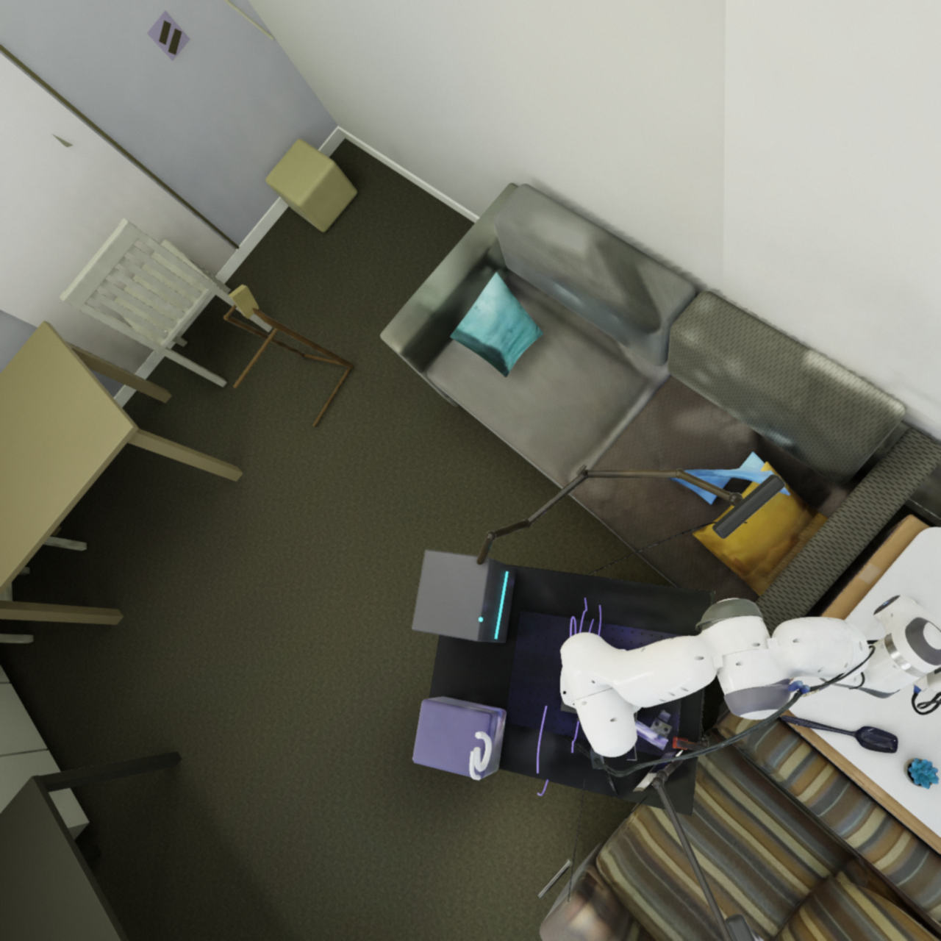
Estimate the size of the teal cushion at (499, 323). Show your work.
Physical size ≈ 23.8 cm
Edges: (473, 304), (529, 345)
Size in pixels = sqrt((529 - 473)^2 + (345 - 304)^2) = 69 px
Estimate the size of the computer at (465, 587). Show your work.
Physical size ≈ 21.1 cm
Edges: (458, 638), (470, 555)
Size in pixels = sqrt((470 - 458)^2 + (638 - 555)^2) = 84 px
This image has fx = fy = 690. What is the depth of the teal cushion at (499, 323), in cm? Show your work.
Distance = focal length * physical size / size in pixels = 690 * 23.8 / 69 = 238.0 cm
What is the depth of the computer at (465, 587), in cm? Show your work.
Distance = focal length * physical size / size in pixels = 690 * 21.1 / 84 = 173.3 cm
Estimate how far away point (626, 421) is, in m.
2.293
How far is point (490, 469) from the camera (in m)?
2.899
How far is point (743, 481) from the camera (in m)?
2.116
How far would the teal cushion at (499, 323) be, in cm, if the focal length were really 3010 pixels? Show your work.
Distance = focal length * physical size / size in pixels = 3010 * 23.8 / 69 = 1038.2 cm
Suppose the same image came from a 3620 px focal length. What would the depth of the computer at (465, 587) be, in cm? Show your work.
Distance = focal length * physical size / size in pixels = 3620 * 21.1 / 84 = 909.3 cm
